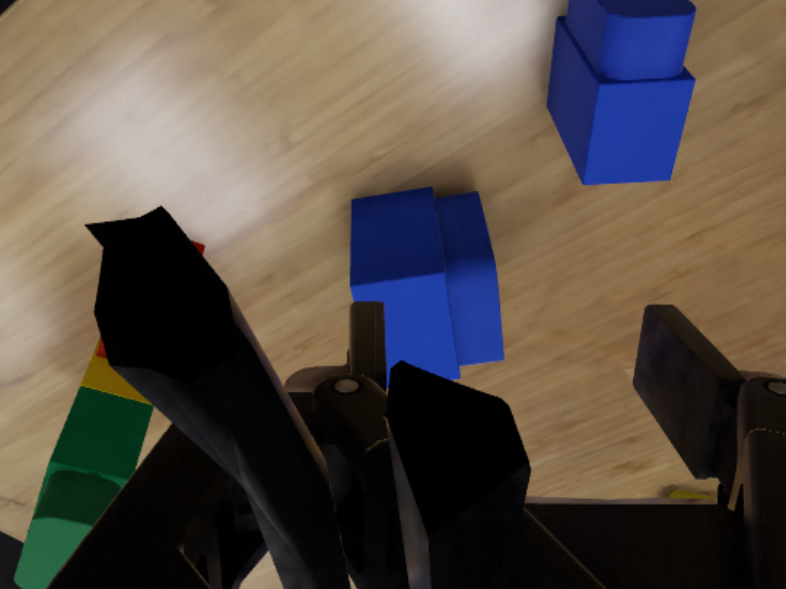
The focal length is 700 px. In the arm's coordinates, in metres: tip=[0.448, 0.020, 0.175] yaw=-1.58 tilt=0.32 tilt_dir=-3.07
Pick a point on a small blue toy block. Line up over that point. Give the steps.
Small blue toy block: pixel (616, 3)
Spot straight below the gripper: (447, 74)
Offset right in the picture ≈ 0.046 m
Offset up in the picture ≈ 0.045 m
Picture right, in the arm's axes = (cos(yaw), sin(yaw)) = (cos(-1.58), sin(-1.58)) = (-0.009, -1.000)
Picture up, in the arm's axes = (-sin(yaw), cos(yaw)) = (1.000, -0.009)
Move = offset right × picture right + offset up × picture up = 0.046 × (-0.009, -1.000) + 0.045 × (1.000, -0.009) = (0.045, -0.046) m
Target = tip + move = (0.448, 0.020) + (0.045, -0.046) = (0.493, -0.026) m
Length of the move = √(0.045² + (-0.046)²) = 0.064 m
Lined up to begin with (within 0.02 m)? 0.064 ≥ 0.02, so no
